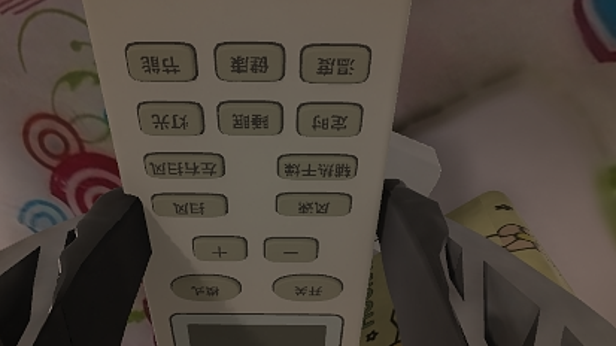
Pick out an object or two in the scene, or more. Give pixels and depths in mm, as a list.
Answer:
- white air conditioner remote (248,155): 80 mm

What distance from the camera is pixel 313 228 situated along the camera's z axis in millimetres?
89

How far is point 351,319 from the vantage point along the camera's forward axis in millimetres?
103

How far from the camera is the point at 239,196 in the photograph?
0.276 feet

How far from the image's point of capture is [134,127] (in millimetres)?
76

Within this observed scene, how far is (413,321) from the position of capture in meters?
0.076

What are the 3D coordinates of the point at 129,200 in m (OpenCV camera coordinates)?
(-0.030, 0.005, 0.081)

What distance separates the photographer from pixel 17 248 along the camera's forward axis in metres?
0.069

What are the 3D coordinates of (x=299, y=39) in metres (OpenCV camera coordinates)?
(-0.001, -0.018, 0.069)

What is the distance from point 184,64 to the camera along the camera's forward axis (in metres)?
0.069

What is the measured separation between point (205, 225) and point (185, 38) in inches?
1.34

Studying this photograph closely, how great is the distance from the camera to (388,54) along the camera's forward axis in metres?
0.071

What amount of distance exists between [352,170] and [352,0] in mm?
27

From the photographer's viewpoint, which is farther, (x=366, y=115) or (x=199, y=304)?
(x=199, y=304)

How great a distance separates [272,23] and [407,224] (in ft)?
0.121
